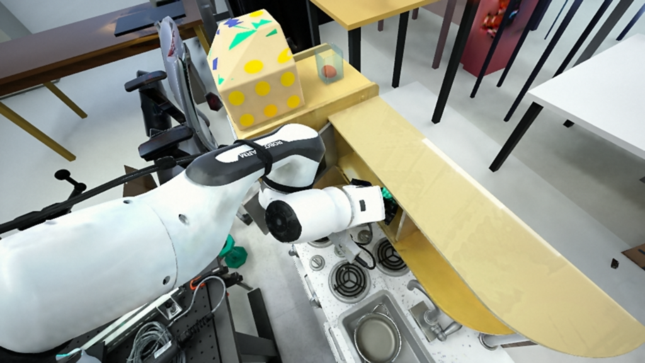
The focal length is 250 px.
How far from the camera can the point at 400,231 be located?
1.840 ft

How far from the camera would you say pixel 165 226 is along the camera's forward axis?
23.7cm

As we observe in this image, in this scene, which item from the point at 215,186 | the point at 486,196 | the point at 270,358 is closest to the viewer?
the point at 215,186

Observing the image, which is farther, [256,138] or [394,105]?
[394,105]

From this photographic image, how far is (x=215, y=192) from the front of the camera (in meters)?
0.279

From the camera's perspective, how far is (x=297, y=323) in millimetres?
1249

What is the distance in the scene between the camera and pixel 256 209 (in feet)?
1.866

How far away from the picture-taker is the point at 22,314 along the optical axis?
16.3 cm

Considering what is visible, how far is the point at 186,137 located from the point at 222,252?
618 millimetres

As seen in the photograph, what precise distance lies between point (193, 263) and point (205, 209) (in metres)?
0.056

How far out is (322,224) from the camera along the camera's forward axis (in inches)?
15.43

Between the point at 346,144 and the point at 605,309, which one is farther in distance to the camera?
the point at 346,144

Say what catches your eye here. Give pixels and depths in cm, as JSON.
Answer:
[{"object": "silver pot", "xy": [384, 346], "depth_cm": 73.9}, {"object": "tap lever", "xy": [440, 337], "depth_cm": 64.2}, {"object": "translucent container", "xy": [332, 69], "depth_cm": 66.0}, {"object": "grey cable", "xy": [162, 334], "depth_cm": 61.0}]

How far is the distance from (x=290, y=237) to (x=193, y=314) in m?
0.481

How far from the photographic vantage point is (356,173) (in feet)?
2.438

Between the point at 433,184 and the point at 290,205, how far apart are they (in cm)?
29.1

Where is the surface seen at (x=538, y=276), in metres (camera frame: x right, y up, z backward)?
(0.322, -0.142, -0.370)

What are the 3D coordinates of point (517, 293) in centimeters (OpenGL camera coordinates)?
(28.3, -16.3, -36.0)
